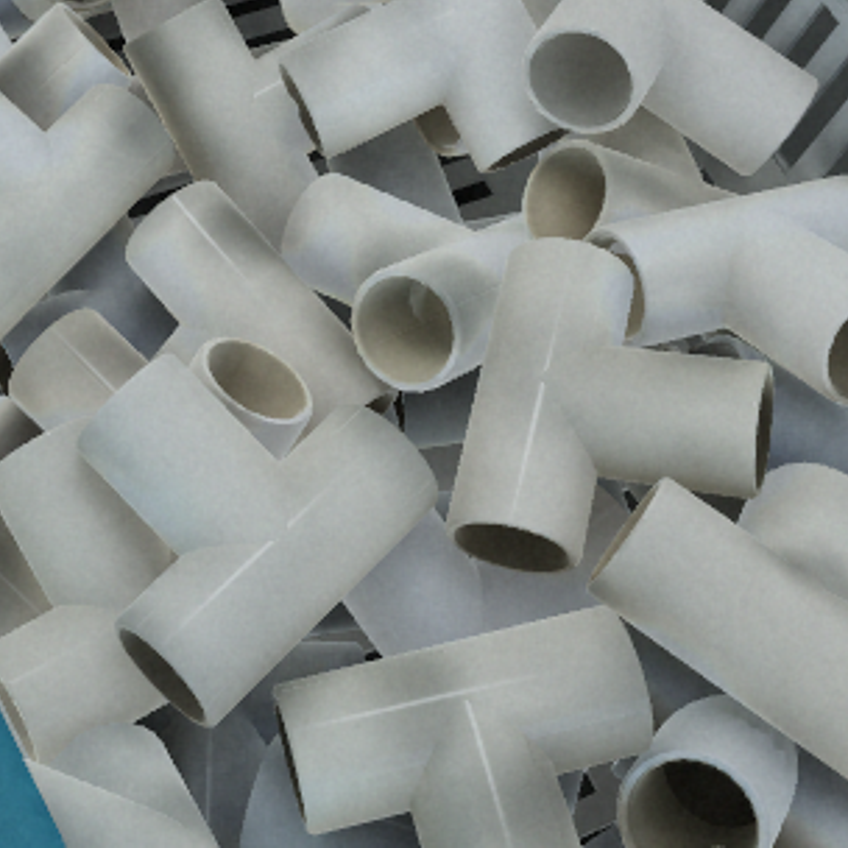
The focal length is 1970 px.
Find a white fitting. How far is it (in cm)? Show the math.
Location: (464, 704)
Endpoints: (295, 798), (652, 711)
Size in pixels = sqrt((652 - 295)**2 + (798 - 711)**2) = 367 px
Physical size ~ 4.4 cm
Distance = focal length * physical size / size in pixels = 1970 * 4.4 / 367 = 23.6 cm
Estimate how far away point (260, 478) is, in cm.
25.3
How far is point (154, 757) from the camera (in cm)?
25.3
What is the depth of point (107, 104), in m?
0.31
